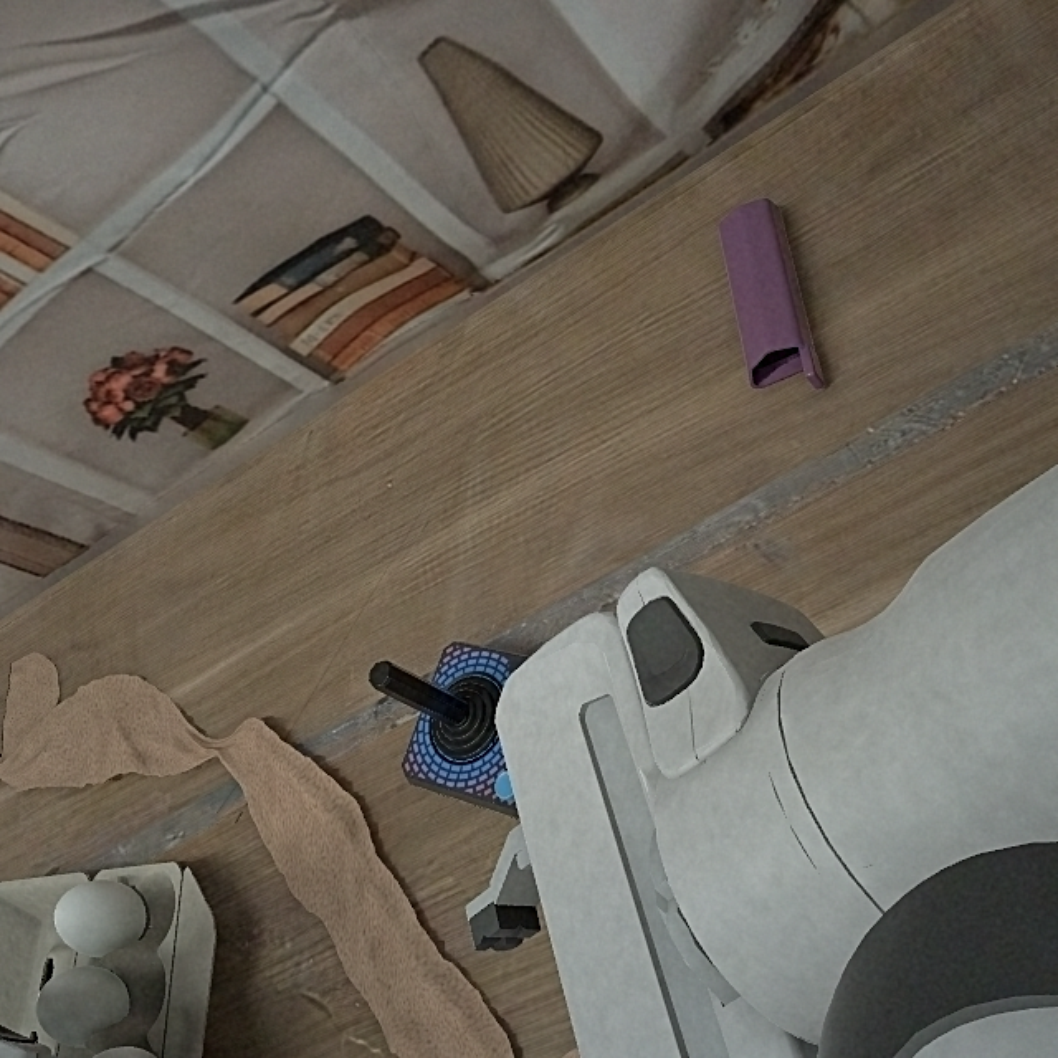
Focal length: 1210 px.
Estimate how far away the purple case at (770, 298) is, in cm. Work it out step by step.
Physical size ≈ 3.7 cm
Edges: (734, 308), (799, 291)
Size in pixels = sqrt((799 - 734)^2 + (308 - 291)^2) = 67 px
Distance from the camera = focal length * physical size / size in pixels = 1210 * 3.7 / 67 = 66.8 cm
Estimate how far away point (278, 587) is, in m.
0.84
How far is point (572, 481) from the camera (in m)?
0.73
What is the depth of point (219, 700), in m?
0.82
